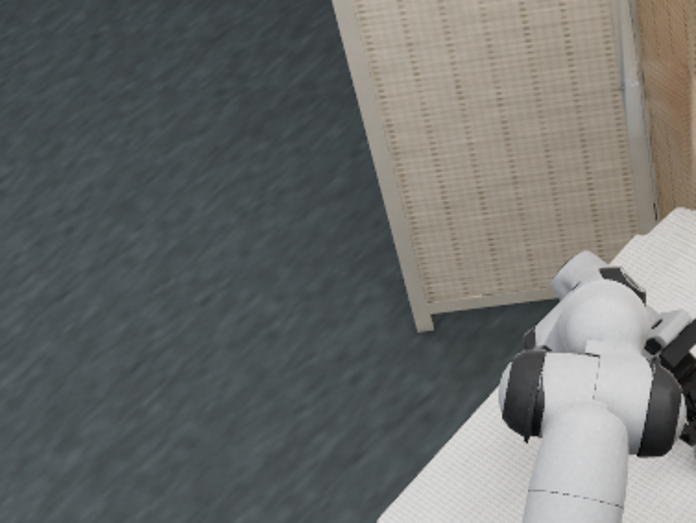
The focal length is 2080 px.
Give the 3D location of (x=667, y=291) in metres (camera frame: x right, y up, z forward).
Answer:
(0.484, -0.045, 3.143)

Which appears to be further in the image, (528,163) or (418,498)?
(528,163)

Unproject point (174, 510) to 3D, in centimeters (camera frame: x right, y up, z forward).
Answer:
(-32.8, -47.1, 391.6)

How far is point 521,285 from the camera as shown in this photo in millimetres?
4066

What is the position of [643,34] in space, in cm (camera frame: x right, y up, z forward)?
(50.6, 38.9, 355.5)

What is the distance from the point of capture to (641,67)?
3.632m

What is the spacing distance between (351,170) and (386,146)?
71.7 cm

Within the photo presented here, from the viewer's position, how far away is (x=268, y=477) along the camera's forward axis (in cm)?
394.0

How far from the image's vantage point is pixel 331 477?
12.856 feet

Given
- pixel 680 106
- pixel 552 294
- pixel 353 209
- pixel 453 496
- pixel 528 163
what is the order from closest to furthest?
pixel 453 496, pixel 680 106, pixel 528 163, pixel 552 294, pixel 353 209

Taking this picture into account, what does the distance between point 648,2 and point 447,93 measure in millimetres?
430

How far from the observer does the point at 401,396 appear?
13.236ft

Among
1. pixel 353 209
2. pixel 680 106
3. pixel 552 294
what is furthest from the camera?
pixel 353 209

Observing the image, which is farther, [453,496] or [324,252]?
[324,252]

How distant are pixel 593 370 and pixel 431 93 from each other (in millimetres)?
1366

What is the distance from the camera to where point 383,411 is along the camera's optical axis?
4015mm

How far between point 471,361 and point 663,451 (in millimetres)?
1662

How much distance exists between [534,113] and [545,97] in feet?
0.140

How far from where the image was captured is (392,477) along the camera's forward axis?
3.898 metres

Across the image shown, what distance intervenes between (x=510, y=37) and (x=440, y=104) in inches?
7.47

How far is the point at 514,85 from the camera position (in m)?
3.699

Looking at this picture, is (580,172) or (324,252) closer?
(580,172)

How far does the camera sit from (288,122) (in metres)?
4.636
